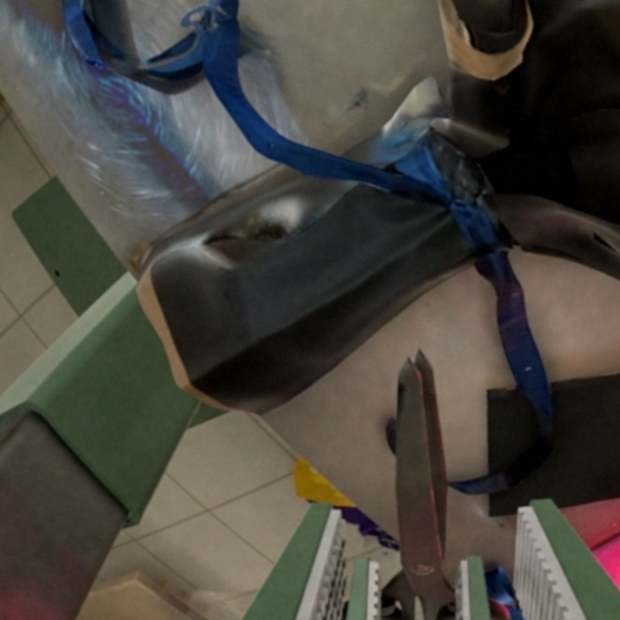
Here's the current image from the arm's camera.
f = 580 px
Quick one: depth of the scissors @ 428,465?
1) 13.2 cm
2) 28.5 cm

1)

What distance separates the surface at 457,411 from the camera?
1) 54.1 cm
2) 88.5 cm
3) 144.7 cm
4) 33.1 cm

4)

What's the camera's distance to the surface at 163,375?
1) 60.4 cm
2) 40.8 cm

1)

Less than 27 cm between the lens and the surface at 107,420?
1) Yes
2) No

2)

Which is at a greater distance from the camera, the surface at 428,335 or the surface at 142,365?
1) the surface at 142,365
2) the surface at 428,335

1)

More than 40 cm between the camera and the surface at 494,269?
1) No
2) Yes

1)

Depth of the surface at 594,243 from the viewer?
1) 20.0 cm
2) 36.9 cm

1)

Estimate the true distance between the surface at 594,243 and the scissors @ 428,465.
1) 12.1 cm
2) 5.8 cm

1)

